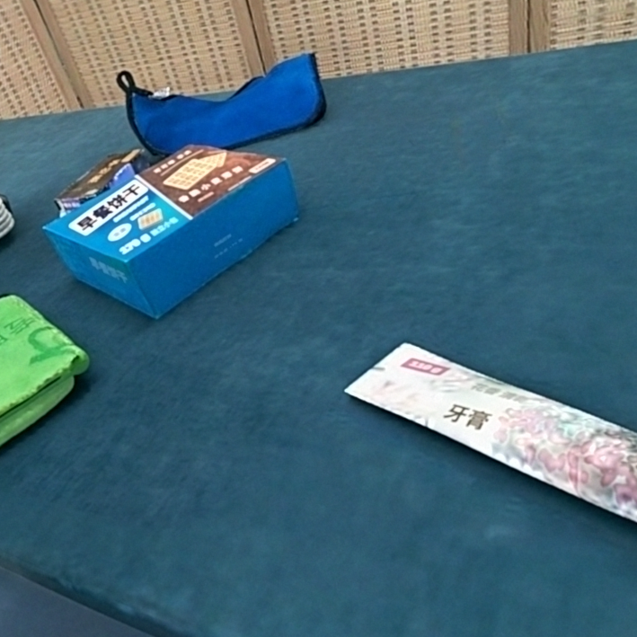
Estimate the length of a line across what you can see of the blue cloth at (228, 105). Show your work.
True span ≈ 22.7 cm
Edges: (126, 115), (325, 97)
Span in the image = √((325 - 126)² + (115 - 97)²) = 200 px
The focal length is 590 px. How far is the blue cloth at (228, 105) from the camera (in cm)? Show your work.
Depth = focal length · true span / span in the image = 590 · 22.7 / 200 = 67.0 cm
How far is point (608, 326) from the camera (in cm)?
31.4
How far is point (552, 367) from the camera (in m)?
0.302
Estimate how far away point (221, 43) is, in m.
1.155
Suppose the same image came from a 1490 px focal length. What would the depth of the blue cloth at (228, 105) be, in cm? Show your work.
Depth = focal length · true span / span in the image = 1490 · 22.7 / 200 = 169.1 cm
